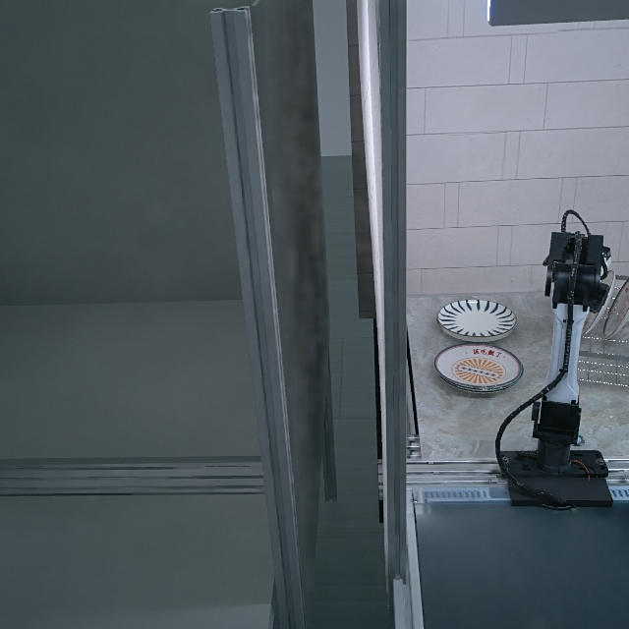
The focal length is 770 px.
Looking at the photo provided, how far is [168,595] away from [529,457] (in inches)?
28.46

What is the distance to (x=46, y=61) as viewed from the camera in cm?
194.8

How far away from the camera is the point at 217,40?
847 millimetres

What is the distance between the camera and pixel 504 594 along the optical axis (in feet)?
4.136

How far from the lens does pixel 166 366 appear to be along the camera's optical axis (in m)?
1.936

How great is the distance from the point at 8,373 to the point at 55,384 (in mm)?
151

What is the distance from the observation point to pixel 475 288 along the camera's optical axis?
86.44 inches

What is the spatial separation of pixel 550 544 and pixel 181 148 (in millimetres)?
1337

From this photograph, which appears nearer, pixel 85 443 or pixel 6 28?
pixel 85 443

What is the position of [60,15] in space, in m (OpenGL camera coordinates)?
(-0.626, 0.738, -1.891)

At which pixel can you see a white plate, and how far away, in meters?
[480,312], 2.046 meters

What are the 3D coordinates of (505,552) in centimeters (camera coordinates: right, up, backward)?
(33.3, -41.5, -133.7)

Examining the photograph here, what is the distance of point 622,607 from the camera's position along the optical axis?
122.5 centimetres

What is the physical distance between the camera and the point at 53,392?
1.861 metres

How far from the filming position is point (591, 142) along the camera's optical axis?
1.984 metres

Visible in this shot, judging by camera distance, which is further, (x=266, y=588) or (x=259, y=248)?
(x=266, y=588)

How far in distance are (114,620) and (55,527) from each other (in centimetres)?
27.5

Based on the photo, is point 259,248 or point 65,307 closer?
point 259,248

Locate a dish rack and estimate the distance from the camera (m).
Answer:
(592, 355), 1.675 m
